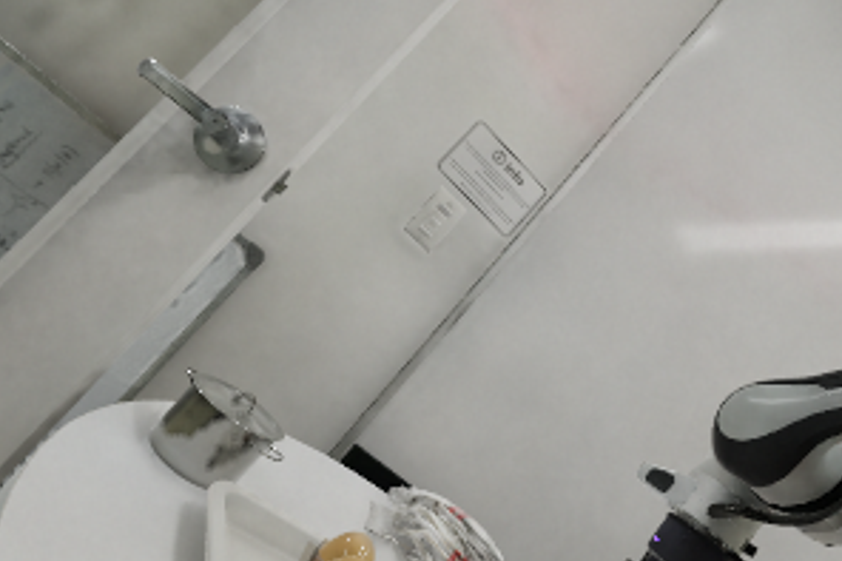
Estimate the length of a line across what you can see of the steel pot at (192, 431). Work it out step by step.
Real span ~ 6.4 cm
Edge pixels: (177, 475), (231, 418)
Span in the image = sqrt((231 - 177)**2 + (475 - 418)**2) = 79 px
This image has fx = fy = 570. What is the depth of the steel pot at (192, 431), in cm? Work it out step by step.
Distance = focal length * real span / span in the image = 570 * 6.4 / 79 = 46.2 cm
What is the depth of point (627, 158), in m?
1.27
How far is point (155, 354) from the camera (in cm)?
101.2
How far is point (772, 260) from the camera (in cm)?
143.6
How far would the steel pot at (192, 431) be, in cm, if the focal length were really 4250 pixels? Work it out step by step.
Distance = focal length * real span / span in the image = 4250 * 6.4 / 79 = 344.3 cm
